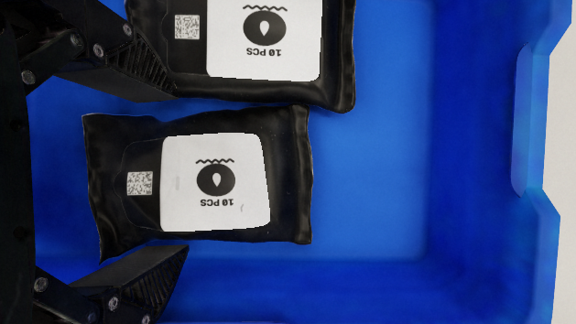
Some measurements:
Assess if the point at (x=87, y=96) is at a larger distance from the camera than the black packet at (x=234, y=177).
Yes.
Work out whether the point at (x=232, y=300) or the point at (x=48, y=96) is the more distant one.
point at (x=48, y=96)
I'd like the distance from the camera to the point at (x=344, y=49). (Unit: centimetres) Leave out the unit.
19.7
Guess how far the point at (x=296, y=253) is from the lens. (Unit: centimetres) Leave out the unit.
21.9
